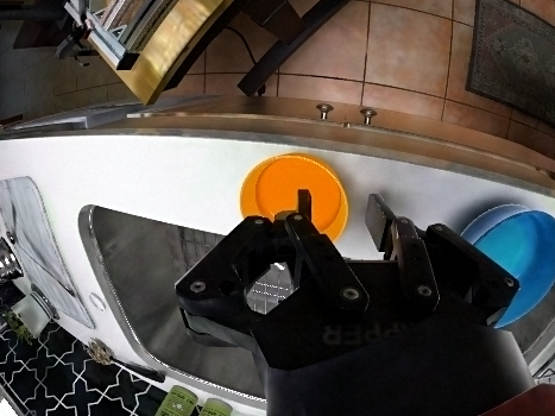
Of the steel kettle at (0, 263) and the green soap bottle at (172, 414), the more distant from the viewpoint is the steel kettle.
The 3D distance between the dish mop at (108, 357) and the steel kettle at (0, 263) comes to 0.49 m.
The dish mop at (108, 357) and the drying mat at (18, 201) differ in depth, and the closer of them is the drying mat.
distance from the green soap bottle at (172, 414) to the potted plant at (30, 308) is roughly 0.53 m
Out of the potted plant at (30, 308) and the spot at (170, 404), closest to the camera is the spot at (170, 404).
